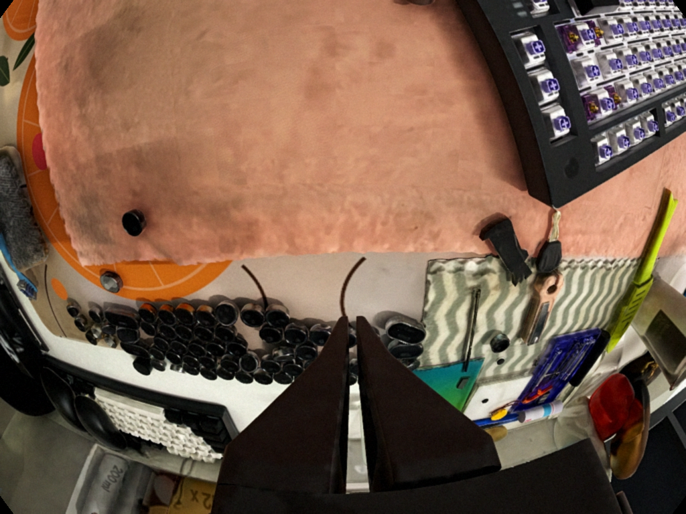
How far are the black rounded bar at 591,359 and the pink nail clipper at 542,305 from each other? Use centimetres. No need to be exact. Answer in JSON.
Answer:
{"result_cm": 15}
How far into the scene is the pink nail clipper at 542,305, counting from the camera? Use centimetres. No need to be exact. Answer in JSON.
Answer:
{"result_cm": 18}
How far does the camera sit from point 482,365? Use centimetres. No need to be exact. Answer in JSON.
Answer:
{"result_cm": 22}
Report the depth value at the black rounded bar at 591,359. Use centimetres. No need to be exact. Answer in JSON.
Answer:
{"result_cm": 22}
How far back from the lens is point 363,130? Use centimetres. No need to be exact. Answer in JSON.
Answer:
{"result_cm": 13}
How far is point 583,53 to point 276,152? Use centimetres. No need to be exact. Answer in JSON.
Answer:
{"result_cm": 18}
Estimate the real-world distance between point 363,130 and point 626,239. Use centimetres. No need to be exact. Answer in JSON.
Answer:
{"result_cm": 24}
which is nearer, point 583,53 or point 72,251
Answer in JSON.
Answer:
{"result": "point 583,53"}
